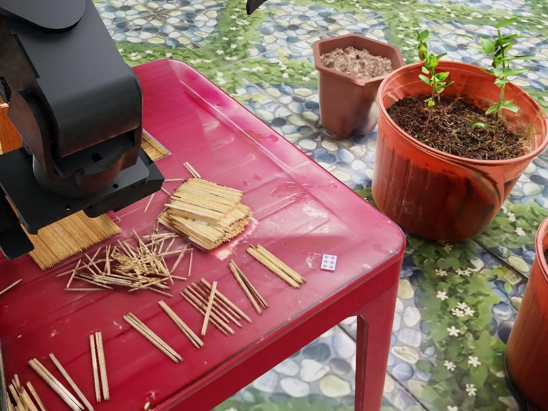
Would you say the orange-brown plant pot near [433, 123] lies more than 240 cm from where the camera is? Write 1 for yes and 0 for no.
0
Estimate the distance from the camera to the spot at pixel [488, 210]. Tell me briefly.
Roughly 123.6 cm.
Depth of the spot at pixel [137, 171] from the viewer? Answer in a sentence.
I'd say 48.1 cm.
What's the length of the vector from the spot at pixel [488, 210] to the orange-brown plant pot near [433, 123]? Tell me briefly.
21.3 cm or so.
